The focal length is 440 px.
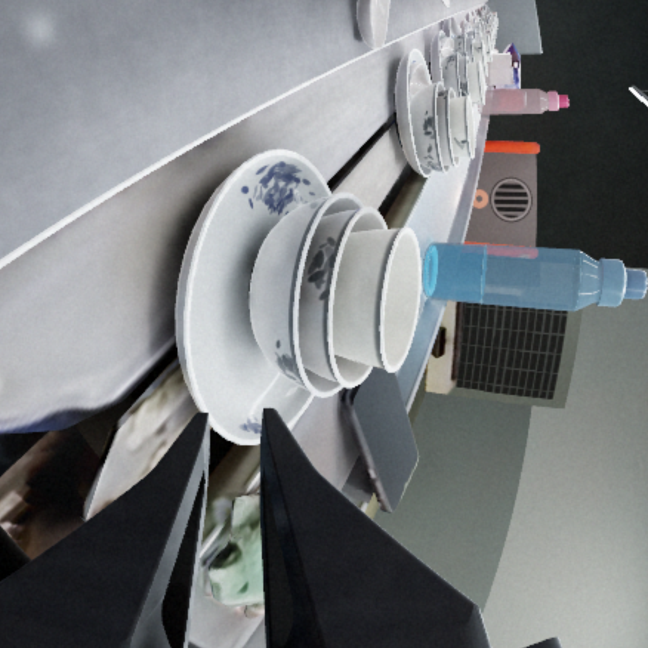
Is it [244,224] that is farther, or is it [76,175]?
[244,224]

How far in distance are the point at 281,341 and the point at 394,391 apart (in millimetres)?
209

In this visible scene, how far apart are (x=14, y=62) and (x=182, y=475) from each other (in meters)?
0.097

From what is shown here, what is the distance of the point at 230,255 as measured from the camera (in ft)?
0.692

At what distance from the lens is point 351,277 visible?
0.199 meters

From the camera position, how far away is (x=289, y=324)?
0.192m

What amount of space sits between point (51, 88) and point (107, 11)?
30mm

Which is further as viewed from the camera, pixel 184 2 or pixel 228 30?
pixel 228 30

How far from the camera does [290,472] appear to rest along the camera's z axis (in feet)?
0.251

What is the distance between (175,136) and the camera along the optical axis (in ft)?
0.412

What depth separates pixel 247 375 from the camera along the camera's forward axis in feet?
0.793

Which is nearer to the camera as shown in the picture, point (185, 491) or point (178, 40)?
point (185, 491)

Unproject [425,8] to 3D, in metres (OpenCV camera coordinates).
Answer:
(0.150, -0.385, 0.453)

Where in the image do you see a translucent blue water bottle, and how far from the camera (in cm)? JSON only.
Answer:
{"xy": [465, 280], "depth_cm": 49.1}

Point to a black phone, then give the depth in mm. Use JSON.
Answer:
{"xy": [397, 462], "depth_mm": 390}

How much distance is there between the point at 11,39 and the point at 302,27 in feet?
0.518

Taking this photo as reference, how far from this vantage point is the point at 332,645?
0.126 feet

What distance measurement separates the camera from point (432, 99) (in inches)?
16.76

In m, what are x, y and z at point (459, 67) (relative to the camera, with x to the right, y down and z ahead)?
(0.232, -0.384, 0.595)
